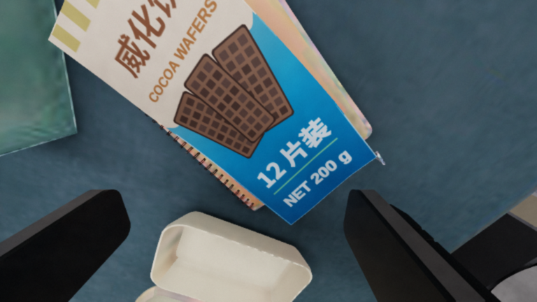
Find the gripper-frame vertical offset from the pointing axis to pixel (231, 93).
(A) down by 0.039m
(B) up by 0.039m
B
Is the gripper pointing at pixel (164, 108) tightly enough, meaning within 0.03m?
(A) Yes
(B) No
B
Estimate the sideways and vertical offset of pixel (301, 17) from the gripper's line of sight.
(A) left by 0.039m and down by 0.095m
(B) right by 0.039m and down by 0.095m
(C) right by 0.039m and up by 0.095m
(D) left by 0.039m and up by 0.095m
C
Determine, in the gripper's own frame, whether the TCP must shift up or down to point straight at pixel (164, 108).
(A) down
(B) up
B
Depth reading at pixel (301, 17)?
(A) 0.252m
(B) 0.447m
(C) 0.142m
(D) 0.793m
C
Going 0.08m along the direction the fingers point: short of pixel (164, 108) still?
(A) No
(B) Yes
A
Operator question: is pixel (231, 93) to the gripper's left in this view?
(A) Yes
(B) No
A
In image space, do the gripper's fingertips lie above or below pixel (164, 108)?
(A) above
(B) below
B
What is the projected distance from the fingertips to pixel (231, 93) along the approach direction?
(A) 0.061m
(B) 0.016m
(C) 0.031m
A
